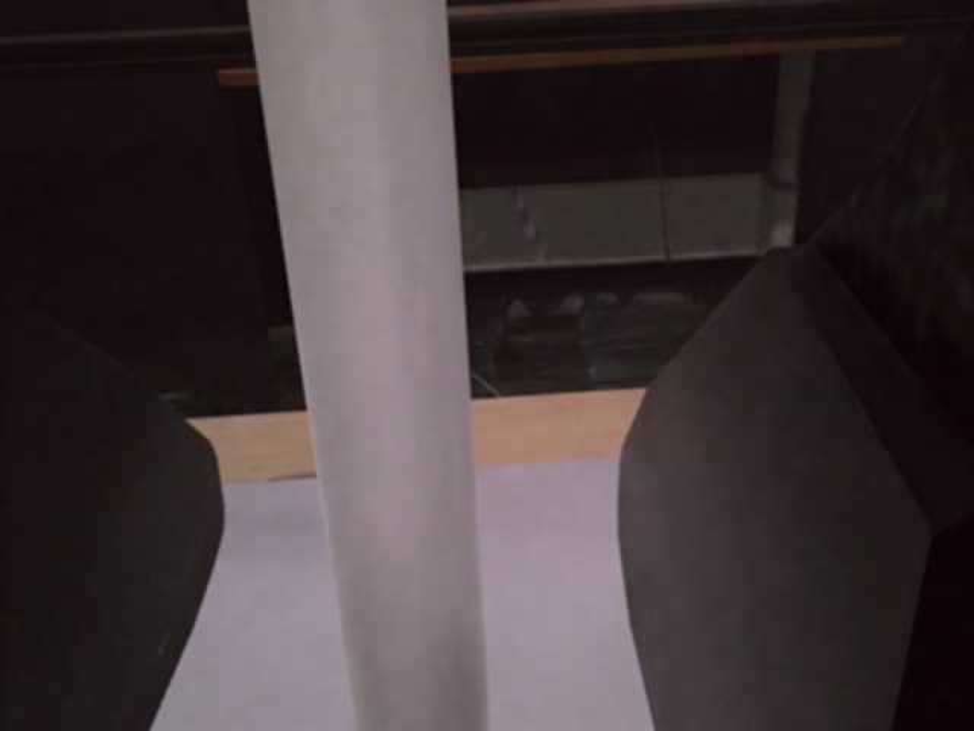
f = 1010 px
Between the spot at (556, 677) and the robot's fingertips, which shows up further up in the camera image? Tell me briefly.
In the camera image, the robot's fingertips appear further up.

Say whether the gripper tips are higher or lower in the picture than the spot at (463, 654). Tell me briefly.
In the picture, the gripper tips appear higher than the spot at (463, 654).

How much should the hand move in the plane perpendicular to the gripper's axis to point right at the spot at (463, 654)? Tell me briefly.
Just 0.2 in to the right and 2.0 in down.

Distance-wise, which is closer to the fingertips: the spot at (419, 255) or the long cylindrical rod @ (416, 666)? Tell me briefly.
The nearer one: the spot at (419, 255).

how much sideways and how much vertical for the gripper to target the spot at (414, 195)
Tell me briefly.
About 0.0 in to the right and 0.7 in up.

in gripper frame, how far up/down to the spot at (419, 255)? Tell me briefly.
Go 0.4 in up.

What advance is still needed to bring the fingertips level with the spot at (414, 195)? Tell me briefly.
0.7 in.

